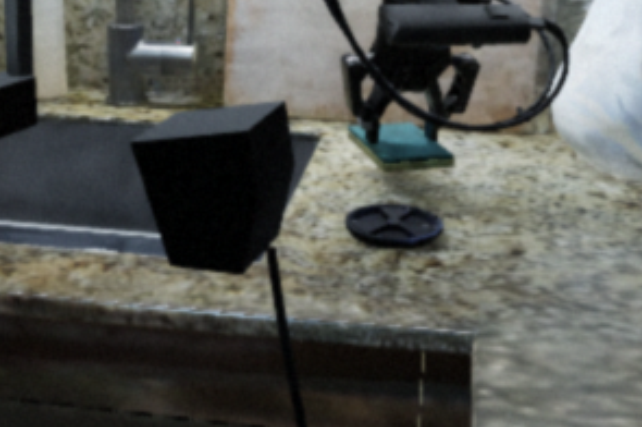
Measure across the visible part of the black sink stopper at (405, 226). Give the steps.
Real size ≈ 8.9 cm
Opposite edges: (346, 226), (443, 226)
Apparent size = 443 − 346 = 97 px
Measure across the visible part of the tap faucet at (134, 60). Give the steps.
Real size ≈ 10.5 cm
Opposite edges: (134, 24), (134, 106)
Apparent size = 106 − 24 = 82 px
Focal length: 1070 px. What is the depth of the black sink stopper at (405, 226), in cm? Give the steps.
Distance from the camera = focal length × real size ÷ apparent size = 1070 × 8.9 ÷ 97 = 98.2 cm
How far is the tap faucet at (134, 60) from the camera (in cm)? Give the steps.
Distance from the camera = focal length × real size ÷ apparent size = 1070 × 10.5 ÷ 82 = 137.0 cm
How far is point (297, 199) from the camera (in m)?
1.07
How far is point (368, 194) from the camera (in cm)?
108.5
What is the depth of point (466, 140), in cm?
127.5
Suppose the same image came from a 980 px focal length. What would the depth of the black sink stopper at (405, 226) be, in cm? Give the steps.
Distance from the camera = focal length × real size ÷ apparent size = 980 × 8.9 ÷ 97 = 89.9 cm
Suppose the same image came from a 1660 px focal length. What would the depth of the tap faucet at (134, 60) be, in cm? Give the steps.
Distance from the camera = focal length × real size ÷ apparent size = 1660 × 10.5 ÷ 82 = 212.6 cm
